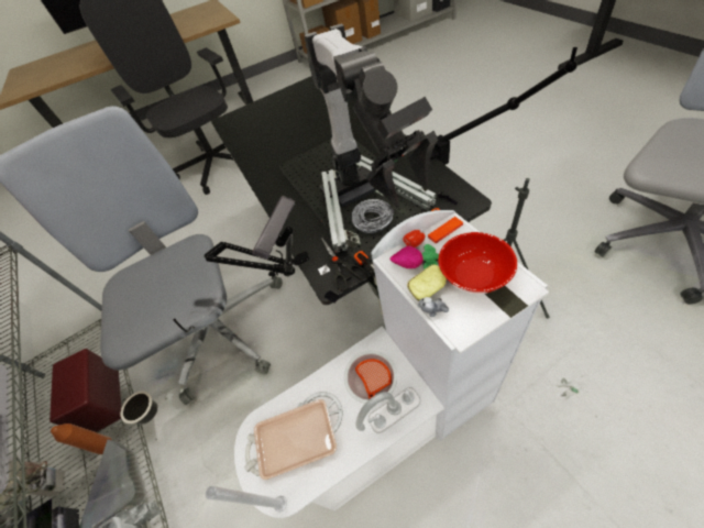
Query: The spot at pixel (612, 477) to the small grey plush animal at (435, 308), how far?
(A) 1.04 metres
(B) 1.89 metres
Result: A
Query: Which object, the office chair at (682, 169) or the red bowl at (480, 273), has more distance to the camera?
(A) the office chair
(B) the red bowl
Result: A
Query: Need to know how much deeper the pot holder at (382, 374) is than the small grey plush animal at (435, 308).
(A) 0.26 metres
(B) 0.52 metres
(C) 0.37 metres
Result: C
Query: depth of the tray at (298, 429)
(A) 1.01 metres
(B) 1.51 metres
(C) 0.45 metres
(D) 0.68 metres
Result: A
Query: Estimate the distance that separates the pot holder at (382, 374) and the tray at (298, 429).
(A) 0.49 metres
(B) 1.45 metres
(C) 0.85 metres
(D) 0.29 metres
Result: D
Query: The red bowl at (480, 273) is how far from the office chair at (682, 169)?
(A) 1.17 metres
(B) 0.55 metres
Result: A
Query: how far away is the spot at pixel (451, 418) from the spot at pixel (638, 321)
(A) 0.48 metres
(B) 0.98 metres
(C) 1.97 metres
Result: B
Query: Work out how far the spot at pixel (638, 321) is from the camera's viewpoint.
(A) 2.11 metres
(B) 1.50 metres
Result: B
